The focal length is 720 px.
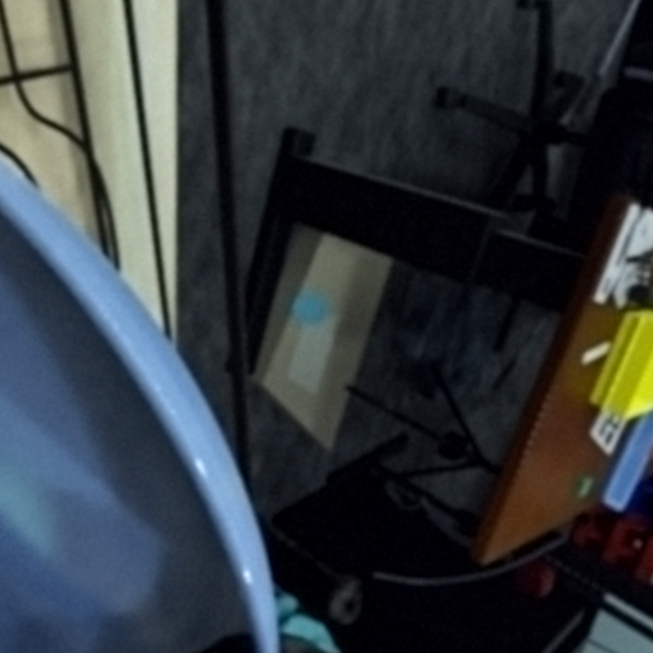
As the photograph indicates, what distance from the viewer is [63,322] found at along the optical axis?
126 mm

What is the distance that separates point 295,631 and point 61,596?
50.44 inches

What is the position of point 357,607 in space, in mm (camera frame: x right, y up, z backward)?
(70, -673, -1671)

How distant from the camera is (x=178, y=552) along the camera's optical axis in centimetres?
13.9

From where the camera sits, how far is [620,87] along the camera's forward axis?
170.0 cm

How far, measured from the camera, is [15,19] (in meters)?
0.275

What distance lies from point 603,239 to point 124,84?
0.951 metres

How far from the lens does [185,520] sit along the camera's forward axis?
0.435 ft

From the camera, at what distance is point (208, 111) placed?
1.414 m

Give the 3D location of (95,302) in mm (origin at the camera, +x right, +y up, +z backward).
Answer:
(-29, 3, -87)

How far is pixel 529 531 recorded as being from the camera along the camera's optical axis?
55.21 inches

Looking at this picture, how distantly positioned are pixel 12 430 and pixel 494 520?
1.196 metres

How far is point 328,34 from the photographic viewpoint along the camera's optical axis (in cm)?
158.4

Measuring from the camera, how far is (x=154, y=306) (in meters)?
0.376

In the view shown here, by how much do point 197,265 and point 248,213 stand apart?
0.555 ft

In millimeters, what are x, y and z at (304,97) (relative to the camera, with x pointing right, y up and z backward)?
(-56, 490, -1595)
